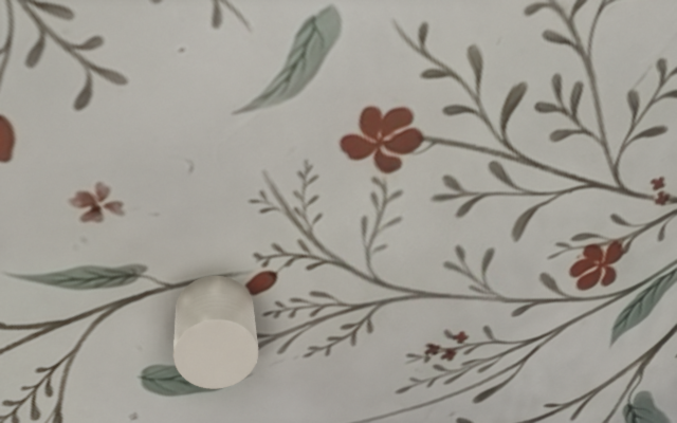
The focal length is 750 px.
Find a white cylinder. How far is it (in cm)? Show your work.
Position in the image: (214, 314)
Edge pixels: (215, 276), (215, 388)
Size in pixels = 388 - 276 = 112 px
Actual size: about 2.8 cm
Distance from the camera = focal length * actual size / size in pixels = 750 * 2.8 / 112 = 18.8 cm
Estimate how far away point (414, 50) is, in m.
0.175
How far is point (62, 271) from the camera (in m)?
0.183
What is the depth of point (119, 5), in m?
0.160
